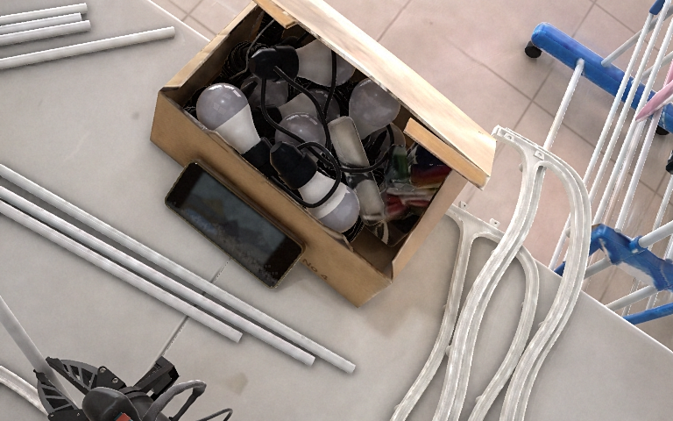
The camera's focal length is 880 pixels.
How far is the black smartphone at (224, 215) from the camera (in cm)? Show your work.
Actual span ≈ 17.1 cm
Edges: (177, 178), (291, 269)
Apparent span = √((291 − 177)² + (269 − 178)²) = 146 px
Depth = focal length × actual span ÷ apparent span = 880 × 17.1 ÷ 146 = 103.1 cm
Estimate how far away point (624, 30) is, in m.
2.299
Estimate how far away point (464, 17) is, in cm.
217.2
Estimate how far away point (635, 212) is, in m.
2.112
